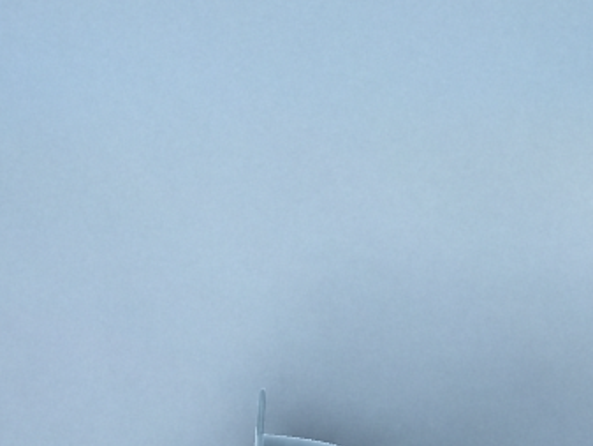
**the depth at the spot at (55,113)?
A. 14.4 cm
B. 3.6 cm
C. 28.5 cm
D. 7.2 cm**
C

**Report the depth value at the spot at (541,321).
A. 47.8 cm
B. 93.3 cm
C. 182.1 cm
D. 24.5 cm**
D

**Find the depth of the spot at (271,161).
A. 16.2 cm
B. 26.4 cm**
B

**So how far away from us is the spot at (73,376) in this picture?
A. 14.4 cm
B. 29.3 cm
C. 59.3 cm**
B

